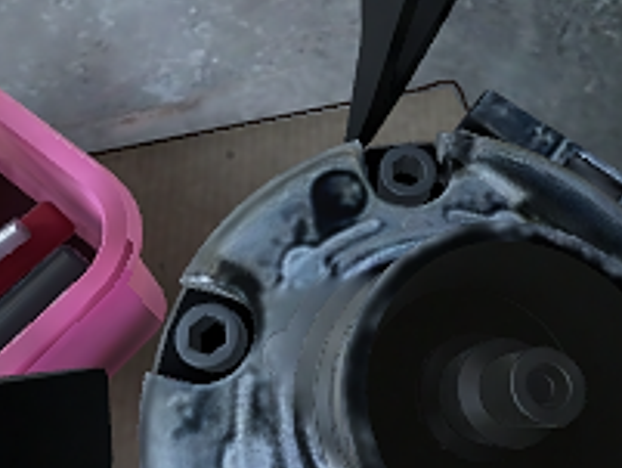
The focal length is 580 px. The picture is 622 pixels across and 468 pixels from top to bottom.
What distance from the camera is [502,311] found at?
0.10 meters

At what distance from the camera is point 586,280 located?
2.92 inches

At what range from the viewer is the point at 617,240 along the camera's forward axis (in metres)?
0.11

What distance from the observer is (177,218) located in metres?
0.32

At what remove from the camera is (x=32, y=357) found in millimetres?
185

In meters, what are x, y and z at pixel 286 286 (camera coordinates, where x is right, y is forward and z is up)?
(-0.003, 0.116, -0.009)

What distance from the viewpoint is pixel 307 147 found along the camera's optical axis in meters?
0.33

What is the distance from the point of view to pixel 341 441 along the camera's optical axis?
3.51 inches

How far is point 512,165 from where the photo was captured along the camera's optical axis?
119mm

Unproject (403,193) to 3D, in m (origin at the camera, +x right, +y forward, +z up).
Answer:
(0.021, 0.124, 0.010)

